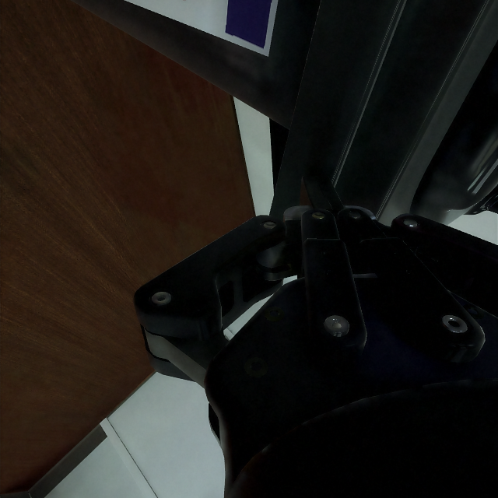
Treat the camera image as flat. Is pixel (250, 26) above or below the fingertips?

Above

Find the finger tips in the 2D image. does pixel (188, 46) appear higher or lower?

Higher

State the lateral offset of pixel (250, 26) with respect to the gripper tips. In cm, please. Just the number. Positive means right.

-3.0

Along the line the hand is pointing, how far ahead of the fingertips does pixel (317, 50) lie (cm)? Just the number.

0.9

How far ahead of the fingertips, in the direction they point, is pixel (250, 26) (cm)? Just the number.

12.8

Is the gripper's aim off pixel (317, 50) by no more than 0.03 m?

No

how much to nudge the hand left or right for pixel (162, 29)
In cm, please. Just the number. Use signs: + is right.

-10.9

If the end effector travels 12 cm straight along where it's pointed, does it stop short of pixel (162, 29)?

Yes

